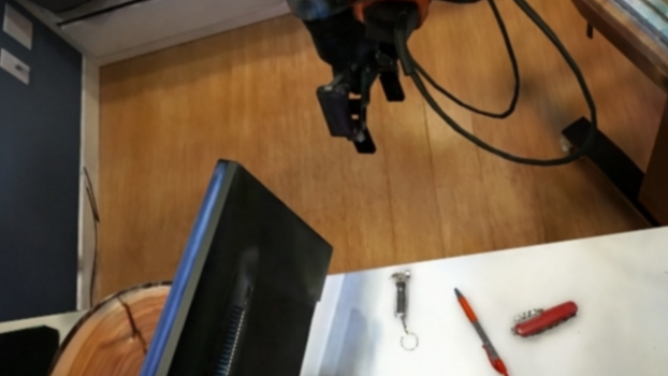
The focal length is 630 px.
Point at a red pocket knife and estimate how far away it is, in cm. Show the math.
Pixel: (561, 309)
Edges: (511, 330), (577, 308)
Size in pixels = sqrt((577 - 511)**2 + (330 - 308)**2) = 70 px
Actual size ~ 9.5 cm
Depth = focal length * actual size / size in pixels = 630 * 9.5 / 70 = 85.5 cm
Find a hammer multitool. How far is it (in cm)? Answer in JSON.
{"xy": [397, 307], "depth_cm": 93.1}
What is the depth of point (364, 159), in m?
1.906
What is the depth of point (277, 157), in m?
2.007
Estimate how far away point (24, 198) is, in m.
1.839
